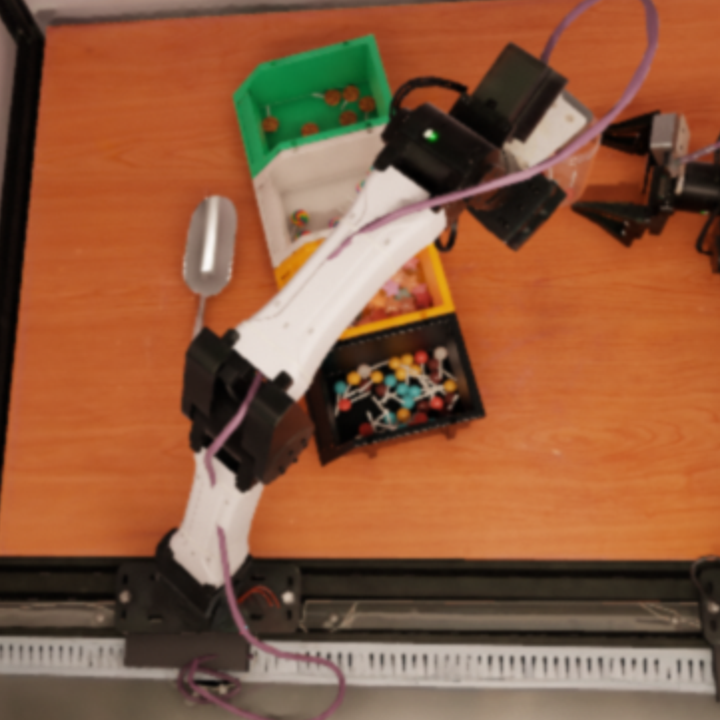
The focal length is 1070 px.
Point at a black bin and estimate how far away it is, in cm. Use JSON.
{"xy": [338, 365], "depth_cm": 120.7}
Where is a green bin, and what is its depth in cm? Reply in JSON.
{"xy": [328, 64], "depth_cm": 129.2}
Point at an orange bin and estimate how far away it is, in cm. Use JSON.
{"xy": [441, 304], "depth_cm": 117.1}
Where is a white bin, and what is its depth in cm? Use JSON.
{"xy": [350, 162], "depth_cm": 127.6}
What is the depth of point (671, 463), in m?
1.151
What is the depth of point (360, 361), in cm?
121.0
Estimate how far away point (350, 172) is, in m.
1.298
